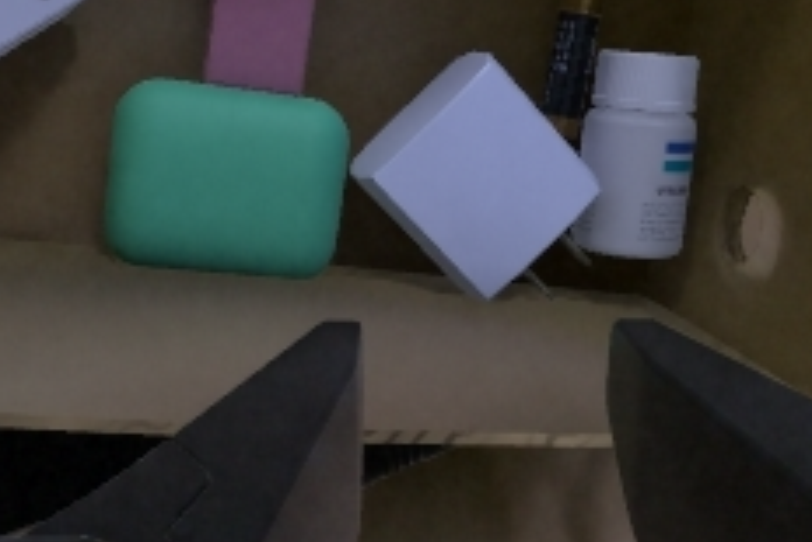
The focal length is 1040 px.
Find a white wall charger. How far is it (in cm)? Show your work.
Pixel: (512, 176)
Endpoints: (409, 104), (549, 244)
Apparent size = √((549 − 409)² + (244 − 104)²) = 198 px
True size ≈ 4.7 cm
Distance from the camera = focal length × true size / apparent size = 1040 × 4.7 / 198 = 24.7 cm
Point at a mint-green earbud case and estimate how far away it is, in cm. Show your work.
Pixel: (190, 159)
Endpoints: (108, 168), (342, 192)
Apparent size = √((342 − 108)² + (192 − 168)²) = 235 px
True size ≈ 5.2 cm
Distance from the camera = focal length × true size / apparent size = 1040 × 5.2 / 235 = 23.0 cm
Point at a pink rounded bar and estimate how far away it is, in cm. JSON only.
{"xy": [267, 61], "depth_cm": 23.9}
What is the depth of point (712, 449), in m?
0.080
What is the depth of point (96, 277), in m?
0.224
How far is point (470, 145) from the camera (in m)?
0.235
